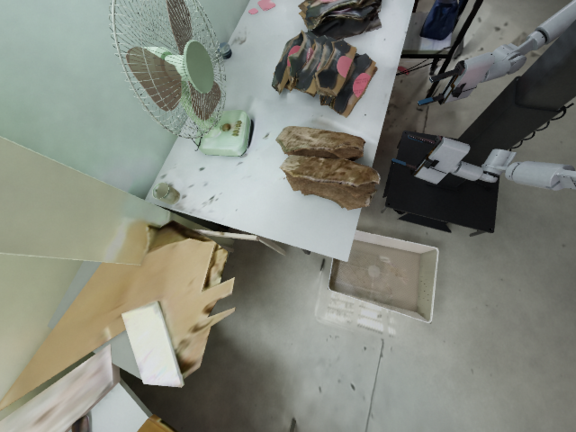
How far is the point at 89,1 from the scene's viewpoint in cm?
67.6

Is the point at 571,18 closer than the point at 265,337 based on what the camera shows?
Yes

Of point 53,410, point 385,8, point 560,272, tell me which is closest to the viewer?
point 53,410

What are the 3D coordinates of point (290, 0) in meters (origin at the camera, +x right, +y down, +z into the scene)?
(0.020, -1.387, 1.304)

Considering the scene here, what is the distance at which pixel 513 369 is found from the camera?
1.12m

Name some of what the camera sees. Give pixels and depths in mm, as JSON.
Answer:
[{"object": "dark curved sheet", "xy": [362, 14], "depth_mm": 1064}, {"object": "light green desk fan", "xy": [199, 73], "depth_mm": 656}, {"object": "plastic basket", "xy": [391, 270], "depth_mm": 1376}, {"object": "white board", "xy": [151, 333], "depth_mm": 778}]

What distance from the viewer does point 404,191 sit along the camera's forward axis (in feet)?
4.05

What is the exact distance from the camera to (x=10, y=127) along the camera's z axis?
594 millimetres

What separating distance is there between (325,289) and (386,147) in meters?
1.24

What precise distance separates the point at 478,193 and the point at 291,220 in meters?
1.14

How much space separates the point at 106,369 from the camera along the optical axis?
793mm

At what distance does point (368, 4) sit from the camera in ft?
3.58

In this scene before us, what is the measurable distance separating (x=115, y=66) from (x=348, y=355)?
1849 millimetres

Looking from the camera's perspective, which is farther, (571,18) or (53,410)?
(53,410)

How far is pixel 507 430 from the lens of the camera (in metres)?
1.05

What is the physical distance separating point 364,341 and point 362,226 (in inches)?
29.81

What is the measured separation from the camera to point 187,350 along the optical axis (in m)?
0.75

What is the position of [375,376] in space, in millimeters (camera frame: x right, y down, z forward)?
(537, 971, 1223)
